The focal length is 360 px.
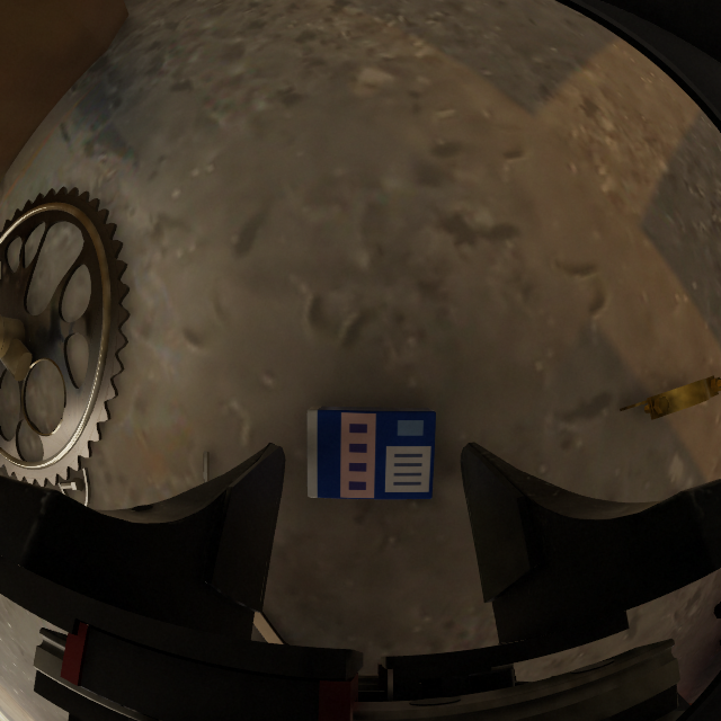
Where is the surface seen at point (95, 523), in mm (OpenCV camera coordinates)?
(-40, 25, 41)

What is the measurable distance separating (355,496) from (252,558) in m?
0.060

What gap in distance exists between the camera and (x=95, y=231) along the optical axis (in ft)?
0.566

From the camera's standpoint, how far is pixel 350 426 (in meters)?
0.153

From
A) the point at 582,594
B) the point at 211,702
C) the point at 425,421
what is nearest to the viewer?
the point at 211,702

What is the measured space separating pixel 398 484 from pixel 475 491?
1.58 inches

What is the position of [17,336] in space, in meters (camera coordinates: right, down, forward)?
(-0.229, -0.016, 0.166)

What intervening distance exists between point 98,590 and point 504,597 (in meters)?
0.110

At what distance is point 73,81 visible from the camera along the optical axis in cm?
18.0

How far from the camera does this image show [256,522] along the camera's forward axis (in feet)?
0.355

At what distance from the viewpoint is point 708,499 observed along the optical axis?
0.096ft

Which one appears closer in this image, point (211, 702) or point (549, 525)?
point (211, 702)

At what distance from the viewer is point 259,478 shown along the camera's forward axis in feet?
0.373

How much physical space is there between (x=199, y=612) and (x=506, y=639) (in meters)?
0.092

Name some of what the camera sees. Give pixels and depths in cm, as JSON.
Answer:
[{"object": "small blue box", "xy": [397, 437], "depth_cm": 15.3}, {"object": "bicycle chainring", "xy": [76, 433], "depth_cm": 16.8}, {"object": "brass clamp", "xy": [668, 406], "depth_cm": 14.1}]

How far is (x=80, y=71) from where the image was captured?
0.573ft

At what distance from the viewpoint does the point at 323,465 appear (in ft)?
0.502

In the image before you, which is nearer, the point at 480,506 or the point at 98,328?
the point at 480,506
